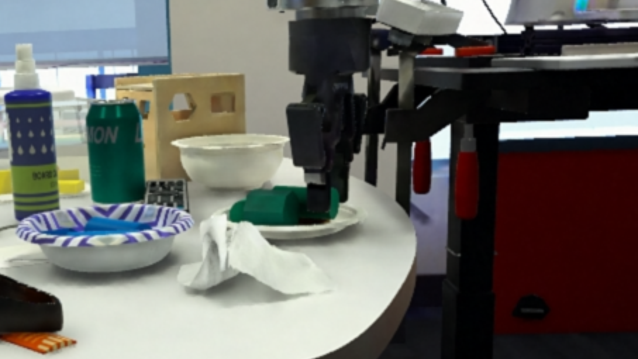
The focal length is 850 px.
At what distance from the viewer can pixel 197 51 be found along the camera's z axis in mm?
2527

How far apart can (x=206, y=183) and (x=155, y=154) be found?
0.386 feet

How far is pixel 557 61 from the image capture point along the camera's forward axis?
0.760 metres

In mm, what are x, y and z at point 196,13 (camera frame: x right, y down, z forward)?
(-360, -482, 2511)

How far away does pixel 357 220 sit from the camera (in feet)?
2.640

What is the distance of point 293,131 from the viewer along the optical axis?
0.756 meters

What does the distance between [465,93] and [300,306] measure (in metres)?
0.462

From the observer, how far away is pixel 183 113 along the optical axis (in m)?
1.294

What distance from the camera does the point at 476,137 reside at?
1058 millimetres

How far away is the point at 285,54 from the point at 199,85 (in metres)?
1.421

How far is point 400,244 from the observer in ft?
2.552

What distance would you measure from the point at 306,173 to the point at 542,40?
1.137ft

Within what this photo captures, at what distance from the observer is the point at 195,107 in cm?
116.3

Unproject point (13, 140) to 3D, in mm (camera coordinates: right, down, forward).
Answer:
(-324, -44, 878)
